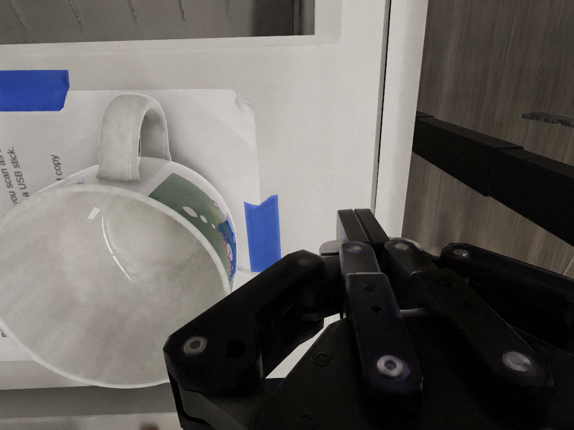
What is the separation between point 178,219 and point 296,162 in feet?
0.350

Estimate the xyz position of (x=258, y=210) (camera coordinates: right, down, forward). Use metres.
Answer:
(-0.021, -0.003, 0.256)

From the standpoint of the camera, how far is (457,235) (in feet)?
4.565

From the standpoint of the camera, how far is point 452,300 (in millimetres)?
90

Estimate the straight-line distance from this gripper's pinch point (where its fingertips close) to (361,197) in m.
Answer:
0.088

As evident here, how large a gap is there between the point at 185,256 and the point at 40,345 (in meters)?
0.098

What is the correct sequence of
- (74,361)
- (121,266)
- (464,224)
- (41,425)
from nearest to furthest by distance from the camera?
1. (74,361)
2. (121,266)
3. (41,425)
4. (464,224)

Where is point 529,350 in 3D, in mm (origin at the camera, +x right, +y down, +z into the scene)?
(50, 28, 74)

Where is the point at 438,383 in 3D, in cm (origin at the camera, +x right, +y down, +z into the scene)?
(3.2, 3.6, 7.5)

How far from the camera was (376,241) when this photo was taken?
135 mm

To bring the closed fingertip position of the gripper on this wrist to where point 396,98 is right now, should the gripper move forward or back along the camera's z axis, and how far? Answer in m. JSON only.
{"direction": "forward", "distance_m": 0.059}

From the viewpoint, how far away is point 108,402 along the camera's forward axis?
324 millimetres

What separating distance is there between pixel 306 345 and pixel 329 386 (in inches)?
9.59

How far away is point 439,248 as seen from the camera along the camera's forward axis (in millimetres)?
1413

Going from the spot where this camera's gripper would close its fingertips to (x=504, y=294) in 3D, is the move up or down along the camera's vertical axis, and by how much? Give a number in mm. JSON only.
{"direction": "down", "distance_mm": 20}

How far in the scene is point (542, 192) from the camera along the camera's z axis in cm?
42.9

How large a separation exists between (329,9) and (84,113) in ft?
0.539

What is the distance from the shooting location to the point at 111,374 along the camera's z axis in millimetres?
203

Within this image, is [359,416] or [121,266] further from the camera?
[121,266]

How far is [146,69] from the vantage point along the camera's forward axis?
21.8 cm

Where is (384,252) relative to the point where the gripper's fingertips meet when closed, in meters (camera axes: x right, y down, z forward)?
(0.003, 0.007, -0.046)

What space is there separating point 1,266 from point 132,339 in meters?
0.086

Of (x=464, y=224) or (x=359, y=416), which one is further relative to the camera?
(x=464, y=224)

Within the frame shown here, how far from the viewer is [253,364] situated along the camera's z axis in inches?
3.16

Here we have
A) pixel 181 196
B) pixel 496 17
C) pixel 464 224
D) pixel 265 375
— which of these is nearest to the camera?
pixel 265 375

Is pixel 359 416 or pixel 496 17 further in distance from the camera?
pixel 496 17

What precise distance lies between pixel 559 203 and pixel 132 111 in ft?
1.473
